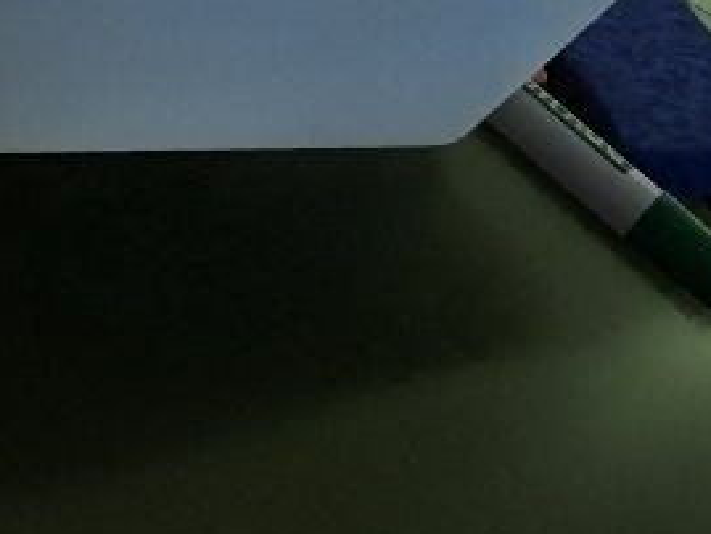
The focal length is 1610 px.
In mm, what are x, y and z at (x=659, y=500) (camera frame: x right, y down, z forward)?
(66, 50, 347)

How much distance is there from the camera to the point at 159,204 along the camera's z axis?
12.69 inches

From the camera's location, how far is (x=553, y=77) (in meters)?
0.51

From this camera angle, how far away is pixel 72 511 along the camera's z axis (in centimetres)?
24.1

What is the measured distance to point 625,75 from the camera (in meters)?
0.49

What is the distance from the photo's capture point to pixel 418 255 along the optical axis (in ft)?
1.22

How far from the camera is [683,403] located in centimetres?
39.3

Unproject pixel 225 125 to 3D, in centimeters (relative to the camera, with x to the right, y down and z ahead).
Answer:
(-2.6, -2.9, 33.1)

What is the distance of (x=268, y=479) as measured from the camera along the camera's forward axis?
0.897 feet

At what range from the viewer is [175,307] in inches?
11.70

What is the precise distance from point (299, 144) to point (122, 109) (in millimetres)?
68

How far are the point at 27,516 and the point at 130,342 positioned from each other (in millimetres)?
52

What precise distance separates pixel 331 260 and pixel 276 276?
0.02 meters

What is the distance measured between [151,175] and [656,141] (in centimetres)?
19.0
